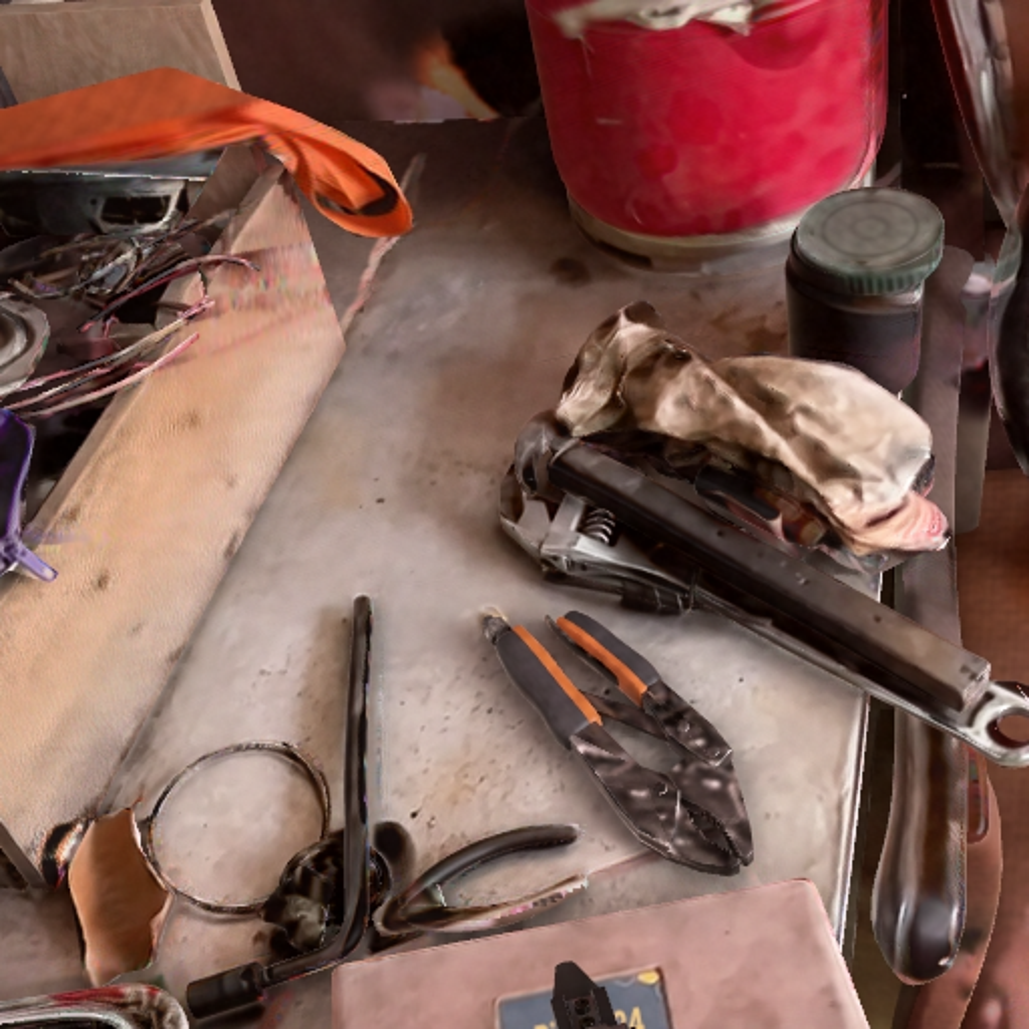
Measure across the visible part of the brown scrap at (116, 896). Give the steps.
Actual span ≈ 5.6 cm
Edge pixels: (72, 903), (172, 889)
Span in the image = √((172 − 72)² + (903 − 889)²) = 101 px
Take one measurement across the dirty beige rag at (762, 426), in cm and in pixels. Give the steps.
Actual span ≈ 25.0 cm
Edge pixels: (582, 344), (938, 507)
Span in the image = √((938 − 582)² + (507 − 344)²) = 392 px
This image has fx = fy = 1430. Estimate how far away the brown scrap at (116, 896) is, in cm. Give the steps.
Distance from the camera = focal length × actual span / span in the image = 1430 × 5.6 / 101 = 79.3 cm
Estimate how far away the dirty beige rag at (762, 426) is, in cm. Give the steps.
Distance from the camera = focal length × actual span / span in the image = 1430 × 25.0 / 392 = 91.2 cm
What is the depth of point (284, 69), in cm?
136.4
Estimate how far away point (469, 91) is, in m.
1.328
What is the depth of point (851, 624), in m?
0.784
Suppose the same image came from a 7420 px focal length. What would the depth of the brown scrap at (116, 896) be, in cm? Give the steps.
Distance from the camera = focal length × actual span / span in the image = 7420 × 5.6 / 101 = 411.4 cm
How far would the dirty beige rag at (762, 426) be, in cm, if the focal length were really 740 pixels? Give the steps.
Distance from the camera = focal length × actual span / span in the image = 740 × 25.0 / 392 = 47.2 cm
